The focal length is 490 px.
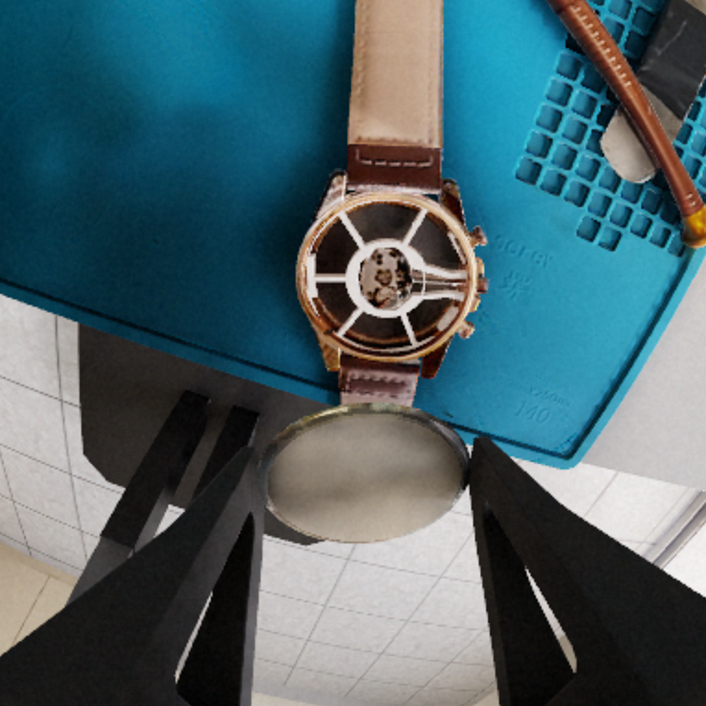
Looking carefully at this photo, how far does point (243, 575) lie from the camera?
3.66 inches

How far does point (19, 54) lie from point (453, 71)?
0.132m

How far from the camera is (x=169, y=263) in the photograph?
14.2cm

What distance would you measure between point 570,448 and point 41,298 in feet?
0.649

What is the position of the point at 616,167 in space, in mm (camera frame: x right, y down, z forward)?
(73, -51, 116)

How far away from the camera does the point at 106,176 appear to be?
129 mm

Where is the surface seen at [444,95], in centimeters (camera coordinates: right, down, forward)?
(2.4, -6.6, 11.4)

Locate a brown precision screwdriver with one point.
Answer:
[693, 209]

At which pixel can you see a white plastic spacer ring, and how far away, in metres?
(363,248), 0.128 metres

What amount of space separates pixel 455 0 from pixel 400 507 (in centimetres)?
12.6

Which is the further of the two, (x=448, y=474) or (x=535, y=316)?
(x=535, y=316)

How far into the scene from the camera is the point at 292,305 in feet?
0.481

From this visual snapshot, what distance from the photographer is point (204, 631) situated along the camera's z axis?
0.086 meters

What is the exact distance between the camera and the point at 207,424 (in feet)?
2.936

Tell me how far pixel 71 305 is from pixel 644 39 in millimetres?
198

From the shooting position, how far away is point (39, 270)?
5.76 inches

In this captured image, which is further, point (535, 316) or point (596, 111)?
point (535, 316)

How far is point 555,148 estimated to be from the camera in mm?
118

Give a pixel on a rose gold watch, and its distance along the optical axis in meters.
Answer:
[381, 170], 0.117 meters

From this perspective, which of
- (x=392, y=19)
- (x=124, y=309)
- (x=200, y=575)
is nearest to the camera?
(x=200, y=575)
